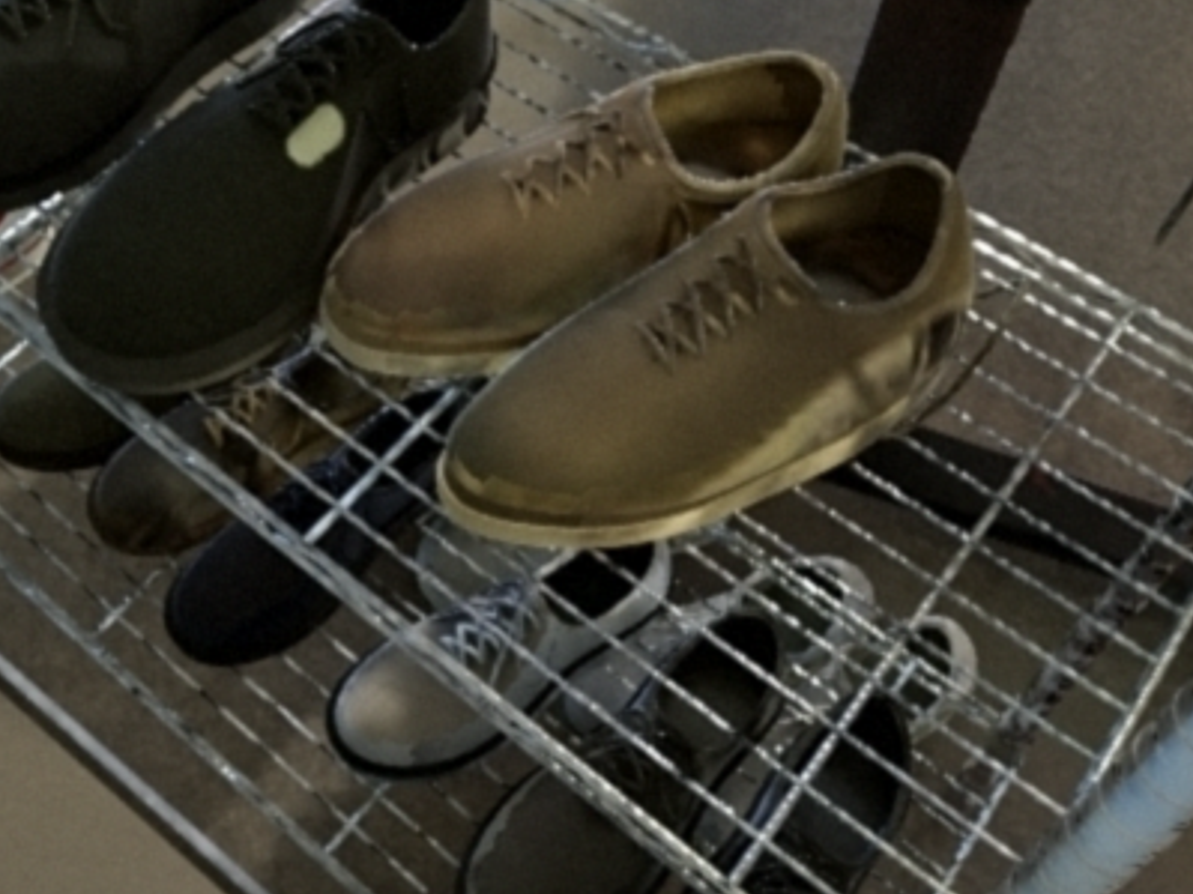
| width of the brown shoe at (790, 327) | 122 mm |
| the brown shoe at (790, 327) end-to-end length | 264 mm |
